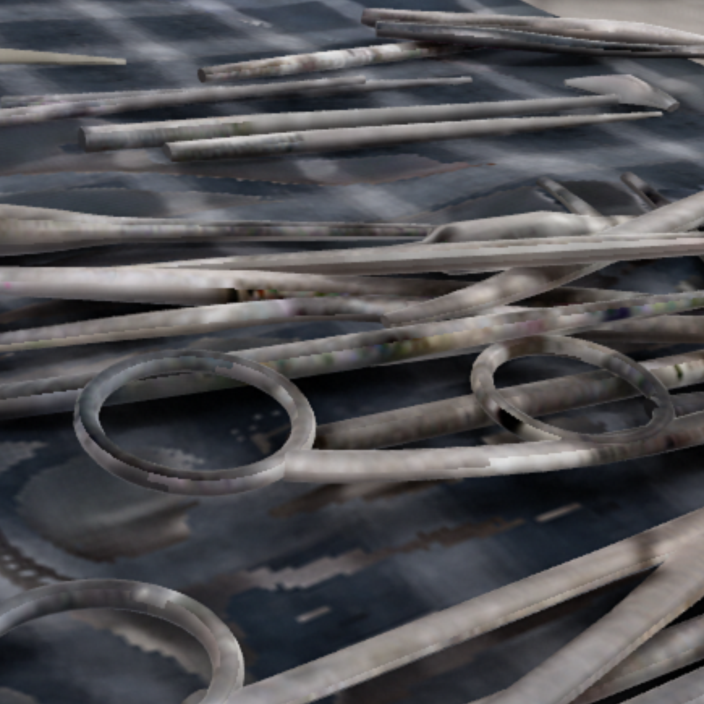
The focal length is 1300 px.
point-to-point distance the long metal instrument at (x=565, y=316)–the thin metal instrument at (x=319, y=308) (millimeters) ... 37
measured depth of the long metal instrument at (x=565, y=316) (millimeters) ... 183
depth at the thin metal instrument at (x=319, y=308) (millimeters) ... 196
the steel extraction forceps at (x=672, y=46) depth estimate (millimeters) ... 366
